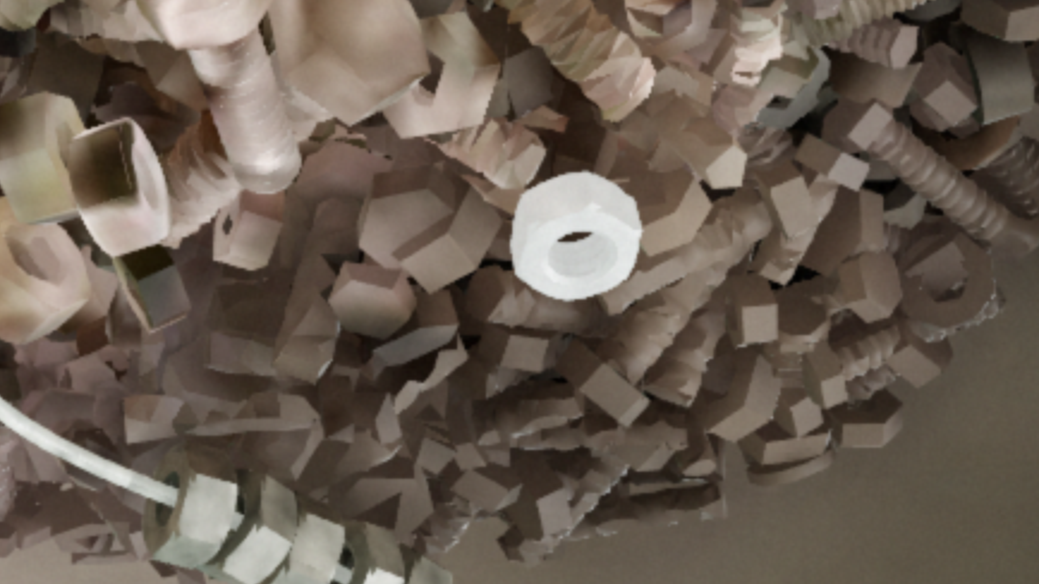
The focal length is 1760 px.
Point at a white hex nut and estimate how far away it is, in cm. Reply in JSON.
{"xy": [578, 190], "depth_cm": 19.3}
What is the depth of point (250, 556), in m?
0.221
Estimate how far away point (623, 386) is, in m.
0.243
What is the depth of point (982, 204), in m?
0.242
